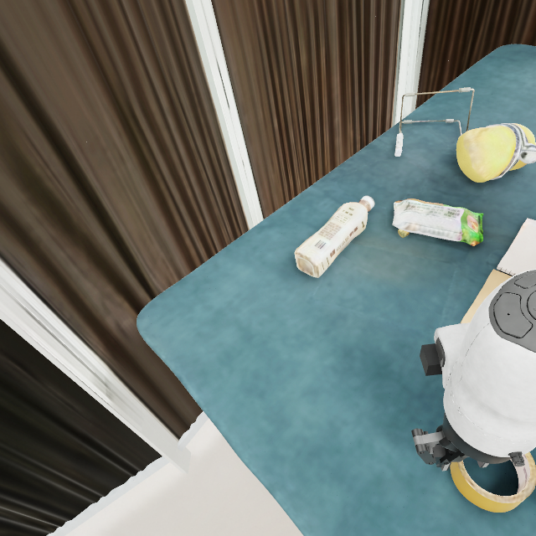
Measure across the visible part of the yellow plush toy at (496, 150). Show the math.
Actual size ≈ 11.8 cm
Edges: (490, 124), (502, 176)
Size in pixels = √((502 − 490)² + (176 − 124)²) = 53 px
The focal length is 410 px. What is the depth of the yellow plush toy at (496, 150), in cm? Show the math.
Distance from the camera = focal length × actual size / size in pixels = 410 × 11.8 / 53 = 91.3 cm
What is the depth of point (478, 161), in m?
0.858
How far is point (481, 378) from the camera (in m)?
0.302
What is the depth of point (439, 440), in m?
0.447
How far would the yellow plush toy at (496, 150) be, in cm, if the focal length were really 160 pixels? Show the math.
Distance from the camera = focal length × actual size / size in pixels = 160 × 11.8 / 53 = 35.6 cm
